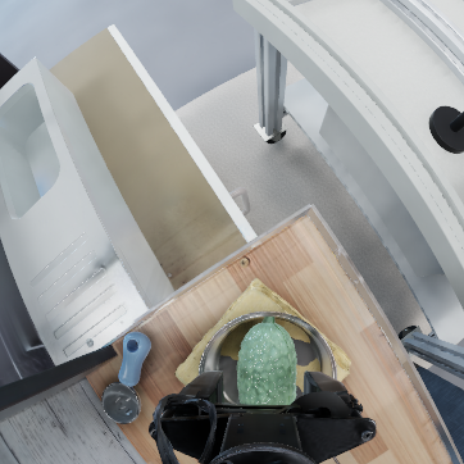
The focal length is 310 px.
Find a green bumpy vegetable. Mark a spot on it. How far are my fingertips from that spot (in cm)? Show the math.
Where the fingertips would meet: pixel (263, 386), depth ≈ 18.2 cm
Green bumpy vegetable: pixel (260, 356), depth ≈ 19.0 cm
Ahead = object depth − fingertip depth = 19.0 − 18.2 = 0.8 cm
Right of the fingertips ≈ -0.2 cm
Down from the fingertips ≈ -1.8 cm
Distance = √(ahead² + right² + down²) = √(0.8² + (-0.2)² + (-1.8)²) = 2.0 cm
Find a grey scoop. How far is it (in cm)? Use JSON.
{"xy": [126, 397], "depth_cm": 23.4}
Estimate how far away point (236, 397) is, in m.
0.229
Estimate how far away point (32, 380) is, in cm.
13.2
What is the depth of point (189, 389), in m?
0.144
